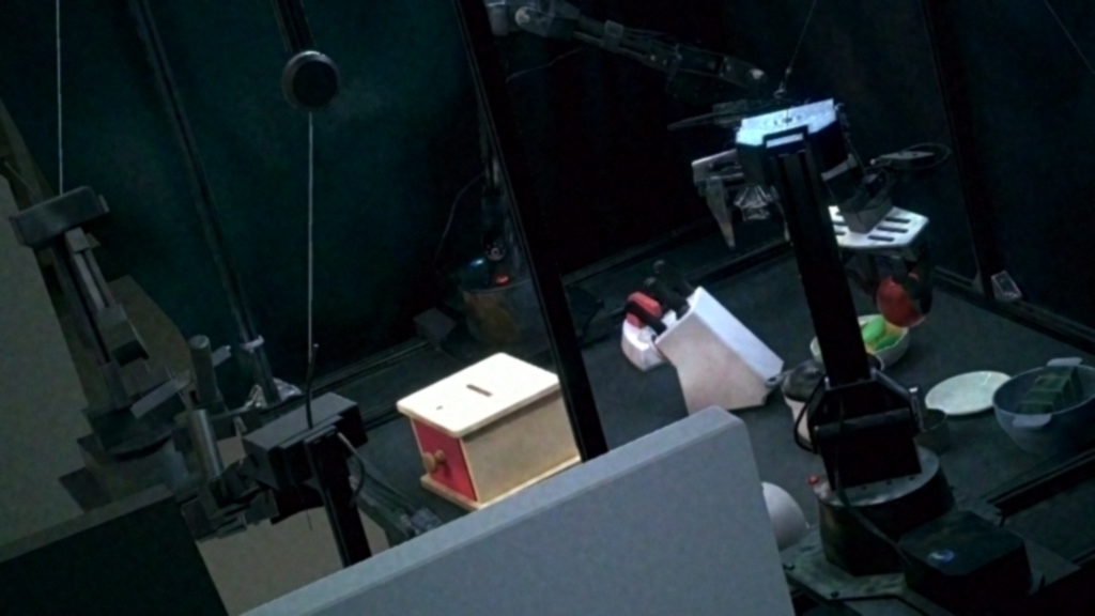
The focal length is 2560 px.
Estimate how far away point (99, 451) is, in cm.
316.2
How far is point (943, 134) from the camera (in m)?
3.042
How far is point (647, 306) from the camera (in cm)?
316.7
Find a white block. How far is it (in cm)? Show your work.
Position in the image: (711, 345)
Edges: (683, 395), (745, 327)
Span in pixels = √((745 − 683)² + (395 − 327)²) = 92 px
Actual span ≈ 11.1 cm
Depth = focal length × actual span ÷ span in pixels = 2560 × 11.1 ÷ 92 = 308.9 cm
